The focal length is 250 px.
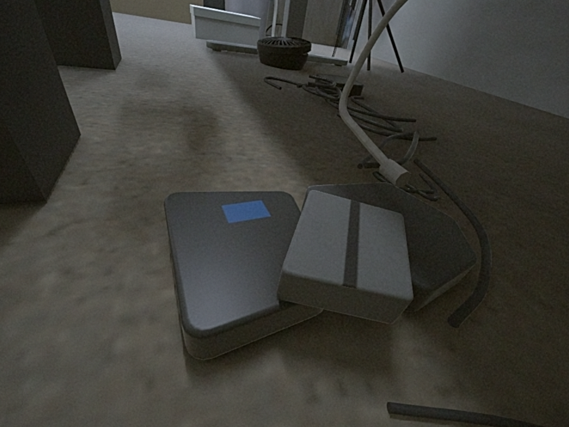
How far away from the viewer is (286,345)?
0.500 ft

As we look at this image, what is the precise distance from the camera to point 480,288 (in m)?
0.203

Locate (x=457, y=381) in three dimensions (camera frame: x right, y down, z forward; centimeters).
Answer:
(10.4, 10.1, 15.2)

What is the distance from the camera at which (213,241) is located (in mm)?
169

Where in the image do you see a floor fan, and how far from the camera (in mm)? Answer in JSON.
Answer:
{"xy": [287, 58], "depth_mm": 899}

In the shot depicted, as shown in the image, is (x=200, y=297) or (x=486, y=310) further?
(x=486, y=310)

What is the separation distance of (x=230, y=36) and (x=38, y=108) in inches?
53.02

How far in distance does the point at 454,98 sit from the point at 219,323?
1272mm

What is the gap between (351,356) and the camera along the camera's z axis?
0.153 meters

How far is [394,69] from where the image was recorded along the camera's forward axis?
1572 millimetres

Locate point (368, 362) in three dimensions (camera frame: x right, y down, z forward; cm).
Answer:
(5.1, 9.0, 15.2)

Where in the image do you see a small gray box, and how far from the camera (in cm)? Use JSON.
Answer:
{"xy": [363, 276], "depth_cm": 13.2}

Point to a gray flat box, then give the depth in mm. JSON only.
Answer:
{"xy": [234, 257], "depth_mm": 161}

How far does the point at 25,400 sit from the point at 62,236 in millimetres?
112

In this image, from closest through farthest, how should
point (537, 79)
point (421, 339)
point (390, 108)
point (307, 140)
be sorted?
point (421, 339)
point (307, 140)
point (390, 108)
point (537, 79)

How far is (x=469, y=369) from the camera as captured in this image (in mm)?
158

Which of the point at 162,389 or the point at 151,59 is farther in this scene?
the point at 151,59

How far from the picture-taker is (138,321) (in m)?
0.150

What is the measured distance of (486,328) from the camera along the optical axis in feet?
0.604

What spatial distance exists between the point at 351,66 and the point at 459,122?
843 millimetres
